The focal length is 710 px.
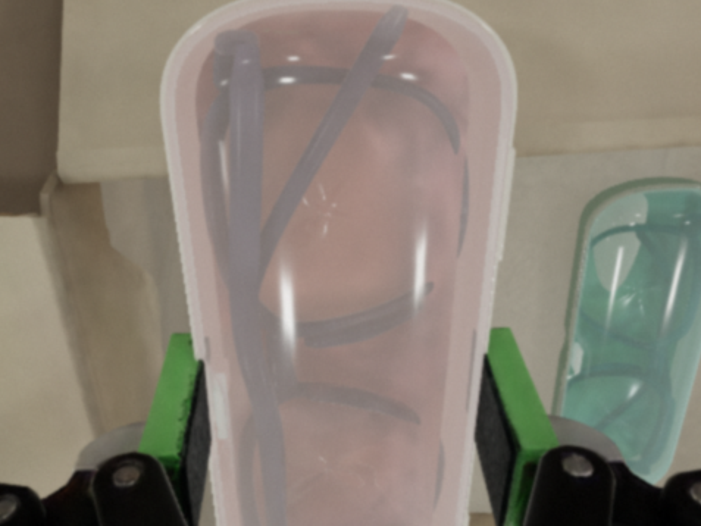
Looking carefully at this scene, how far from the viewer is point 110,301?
0.805 ft

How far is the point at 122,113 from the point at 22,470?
132mm

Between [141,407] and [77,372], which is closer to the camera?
[77,372]

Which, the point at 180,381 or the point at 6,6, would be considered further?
the point at 6,6

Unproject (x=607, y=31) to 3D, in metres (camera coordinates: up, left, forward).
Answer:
(0.065, -0.073, 0.209)

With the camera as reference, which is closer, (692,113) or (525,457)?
(525,457)

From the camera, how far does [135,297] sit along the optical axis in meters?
0.278

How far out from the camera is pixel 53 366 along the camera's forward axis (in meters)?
0.217

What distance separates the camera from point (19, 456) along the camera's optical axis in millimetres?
239

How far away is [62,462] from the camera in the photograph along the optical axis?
0.238 meters

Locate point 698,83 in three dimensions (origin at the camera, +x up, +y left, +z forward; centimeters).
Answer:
(5.0, -9.7, 20.6)

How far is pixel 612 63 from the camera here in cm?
20.7

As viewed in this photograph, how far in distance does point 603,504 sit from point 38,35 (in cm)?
26.2

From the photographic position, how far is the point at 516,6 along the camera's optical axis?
0.691 ft

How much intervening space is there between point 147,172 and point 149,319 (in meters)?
0.114

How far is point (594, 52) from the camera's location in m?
0.208

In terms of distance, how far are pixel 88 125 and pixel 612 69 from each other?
0.148 metres
